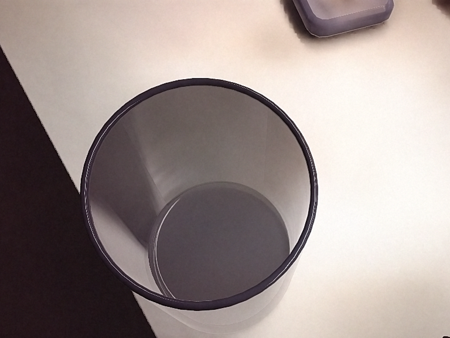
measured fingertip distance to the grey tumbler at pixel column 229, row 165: 14 cm
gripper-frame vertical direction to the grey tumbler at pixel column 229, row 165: down
